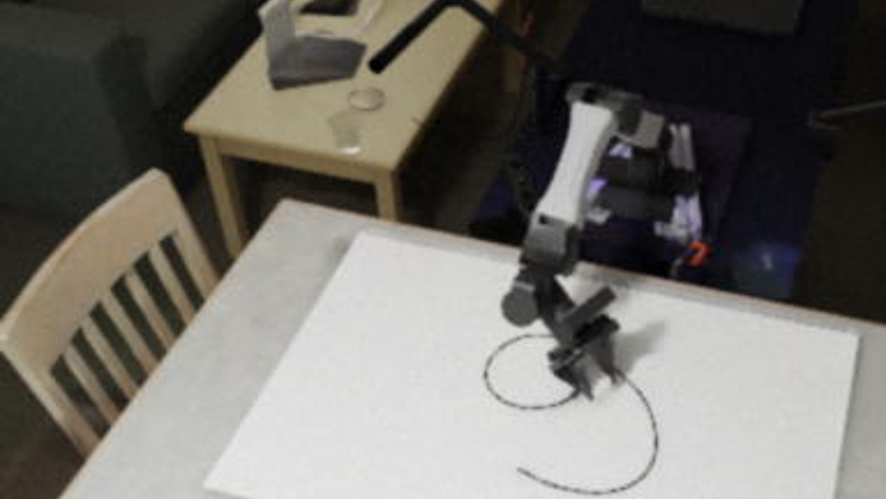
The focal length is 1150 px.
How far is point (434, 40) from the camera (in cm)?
308.1
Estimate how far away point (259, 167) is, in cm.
340.1
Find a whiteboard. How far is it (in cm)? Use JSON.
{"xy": [379, 384], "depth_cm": 181.7}
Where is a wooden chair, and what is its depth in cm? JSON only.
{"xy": [35, 315], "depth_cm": 174.5}
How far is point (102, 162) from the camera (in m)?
2.949
